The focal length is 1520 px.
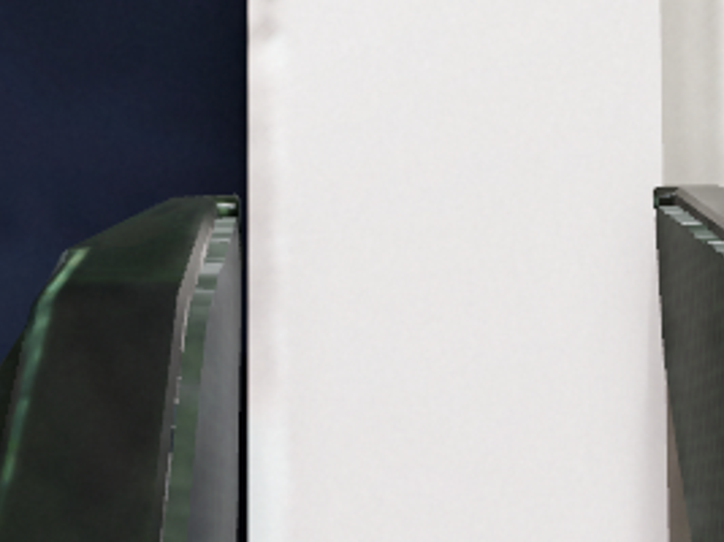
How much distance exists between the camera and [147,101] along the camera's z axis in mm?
119

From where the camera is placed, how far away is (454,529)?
9.9 cm

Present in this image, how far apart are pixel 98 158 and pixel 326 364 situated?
1.15 inches

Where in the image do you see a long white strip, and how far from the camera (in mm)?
(484,462), 100 mm

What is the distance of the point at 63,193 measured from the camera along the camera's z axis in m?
0.118

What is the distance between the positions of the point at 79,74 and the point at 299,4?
23 millimetres

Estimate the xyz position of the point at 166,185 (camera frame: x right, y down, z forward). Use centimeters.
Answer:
(-1.5, -0.7, 11.8)

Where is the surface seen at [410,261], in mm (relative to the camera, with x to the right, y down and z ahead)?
(3, -1, 102)

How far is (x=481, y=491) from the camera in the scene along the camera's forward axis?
0.099m

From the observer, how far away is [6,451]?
6.5 cm

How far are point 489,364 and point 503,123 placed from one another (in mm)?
17

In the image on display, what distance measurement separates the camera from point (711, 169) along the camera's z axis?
11.5cm

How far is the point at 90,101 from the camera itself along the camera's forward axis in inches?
4.69

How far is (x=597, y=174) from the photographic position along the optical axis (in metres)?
0.103
